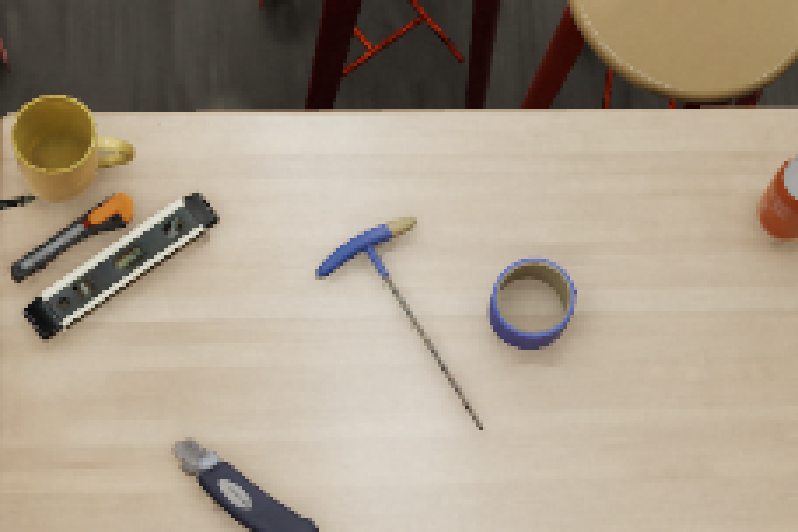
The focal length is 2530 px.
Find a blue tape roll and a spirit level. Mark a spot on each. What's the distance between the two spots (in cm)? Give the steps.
Blue tape roll: pixel (558, 278), depth ≈ 269.3 cm
Spirit level: pixel (47, 320), depth ≈ 263.3 cm
Offset across the image ≈ 53.4 cm
Depth offset = 269.3 - 263.3 = 6.0 cm
Straight-line distance = sqrt(offset across the image^2 + depth offset^2) = sqrt(53.4^2 + 6.0^2) = 53.7 cm
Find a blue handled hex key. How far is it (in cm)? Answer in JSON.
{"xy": [344, 253], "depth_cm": 269.4}
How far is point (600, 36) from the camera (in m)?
3.183
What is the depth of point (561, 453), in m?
2.669
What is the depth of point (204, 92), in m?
3.808
